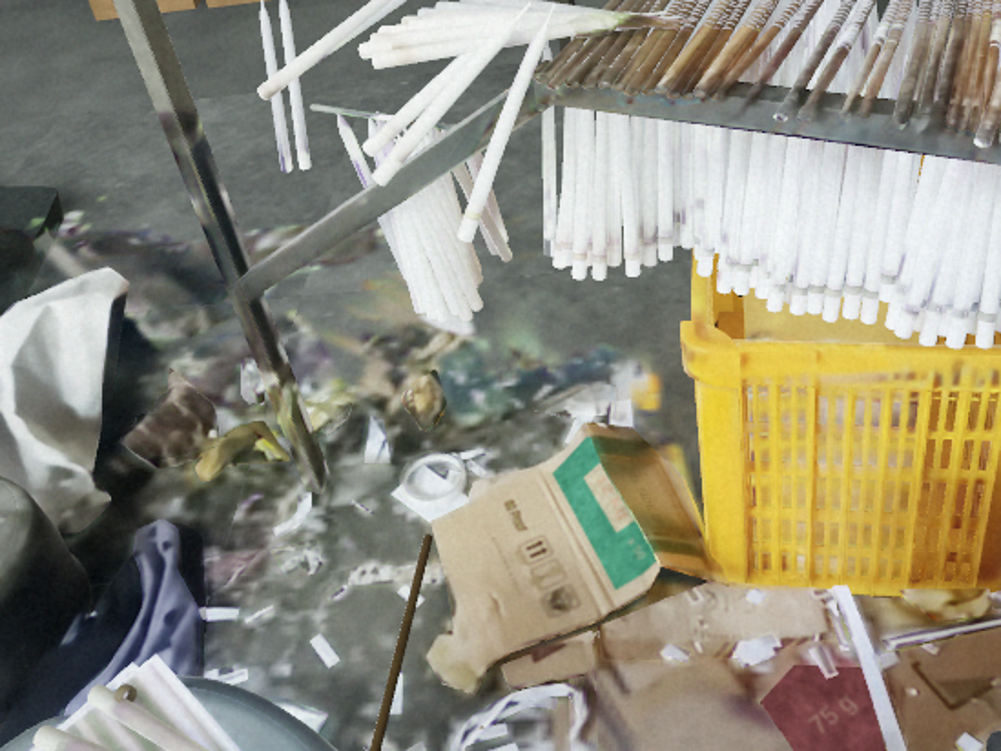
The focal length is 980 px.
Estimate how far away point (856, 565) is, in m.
1.04
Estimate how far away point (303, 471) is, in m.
1.27
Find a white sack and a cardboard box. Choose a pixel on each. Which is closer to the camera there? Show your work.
White sack: pixel (70, 354), depth ≈ 140.5 cm
Cardboard box: pixel (578, 545), depth ≈ 112.7 cm
Compare the depths: 112.7 < 140.5
Closer to the camera: cardboard box
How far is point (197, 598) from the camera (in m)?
1.17
